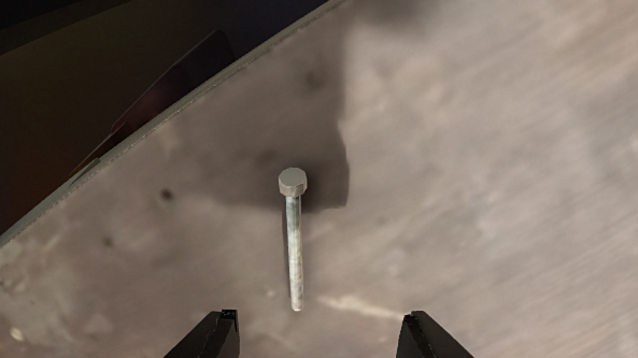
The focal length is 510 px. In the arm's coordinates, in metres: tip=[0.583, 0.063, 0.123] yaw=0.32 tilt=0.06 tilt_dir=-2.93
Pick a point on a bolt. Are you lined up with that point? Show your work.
Bolt: at (295, 186)
Going straight down, the gripper lands at: (327, 233)
Gap right in the picture: about -0.007 m
Gap up in the picture: about 0.018 m
Picture right, in the arm's axes = (cos(yaw), sin(yaw)) = (cos(0.32), sin(0.32)) = (0.949, 0.315)
Picture up, in the arm's axes = (-sin(yaw), cos(yaw)) = (-0.315, 0.949)
Move = gap right * picture right + gap up * picture up = -0.007 * (0.949, 0.315) + 0.018 * (-0.315, 0.949) = (-0.012, 0.015) m
Goal = tip + move = (0.583, 0.063) + (-0.012, 0.015) = (0.571, 0.078) m
Distance to move = sqrt((-0.012)^2 + 0.015^2) = 0.019 m
Lined up (within 0.02 m)? 0.019 < 0.02, so yes
